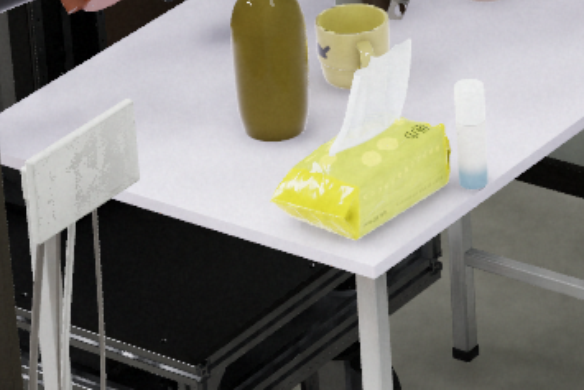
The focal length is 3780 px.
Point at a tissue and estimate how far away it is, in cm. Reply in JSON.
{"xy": [377, 106], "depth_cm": 406.1}
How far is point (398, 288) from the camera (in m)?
4.870
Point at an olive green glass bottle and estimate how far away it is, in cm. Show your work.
Position in the image: (282, 32)
Opposite edges: (230, 25), (303, 21)
Size in pixels = √((303 - 230)² + (25 - 21)²) = 73 px
Actual size ≈ 8.2 cm
Distance = focal length × actual size / size in pixels = 3780 × 8.2 / 73 = 424.6 cm
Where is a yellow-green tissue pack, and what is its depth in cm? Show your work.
Position in the image: (361, 171)
Opposite edges: (296, 218), (445, 126)
Size in pixels = √((445 - 296)² + (218 - 126)²) = 175 px
Actual size ≈ 19.3 cm
Distance = focal length × actual size / size in pixels = 3780 × 19.3 / 175 = 416.9 cm
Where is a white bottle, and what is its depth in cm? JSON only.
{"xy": [468, 176], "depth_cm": 409.1}
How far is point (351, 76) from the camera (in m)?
4.330
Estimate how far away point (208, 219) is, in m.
4.090
